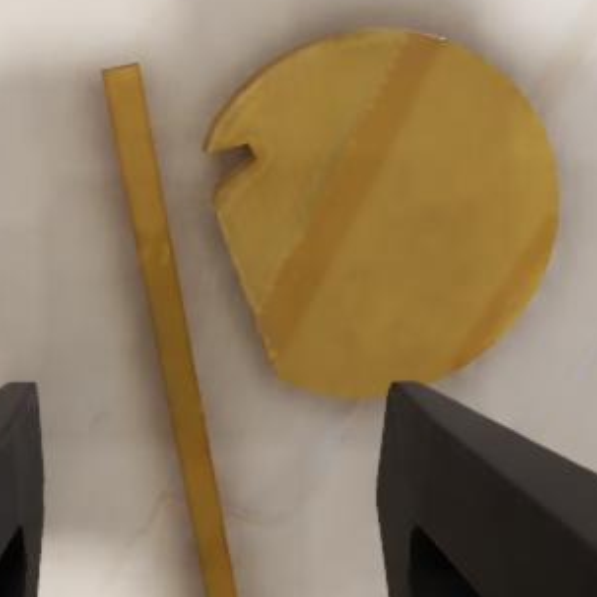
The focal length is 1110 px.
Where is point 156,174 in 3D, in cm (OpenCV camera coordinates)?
(-1.9, -1.7, 14.9)

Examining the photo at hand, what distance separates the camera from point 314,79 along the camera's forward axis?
0.150 meters

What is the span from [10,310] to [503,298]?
0.237 feet

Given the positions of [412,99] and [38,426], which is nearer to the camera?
[38,426]

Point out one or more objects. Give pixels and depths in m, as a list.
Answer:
- thin wooden stick (205,503): 0.168 m

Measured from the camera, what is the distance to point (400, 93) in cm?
15.4

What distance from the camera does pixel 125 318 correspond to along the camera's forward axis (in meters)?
0.159

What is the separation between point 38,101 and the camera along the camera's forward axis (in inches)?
5.75

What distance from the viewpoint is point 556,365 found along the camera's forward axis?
0.178 m

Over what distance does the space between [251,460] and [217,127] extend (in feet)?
0.174

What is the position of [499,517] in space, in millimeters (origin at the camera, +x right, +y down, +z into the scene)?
(13, 14, 74)

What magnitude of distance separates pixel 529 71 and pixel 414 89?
0.71 inches

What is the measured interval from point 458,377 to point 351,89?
0.050 m

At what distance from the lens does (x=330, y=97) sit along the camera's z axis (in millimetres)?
152

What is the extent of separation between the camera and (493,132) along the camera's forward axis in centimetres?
15.9

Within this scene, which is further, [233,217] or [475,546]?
[233,217]

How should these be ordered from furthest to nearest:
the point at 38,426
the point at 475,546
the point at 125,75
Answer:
1. the point at 125,75
2. the point at 38,426
3. the point at 475,546

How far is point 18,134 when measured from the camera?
0.482 feet
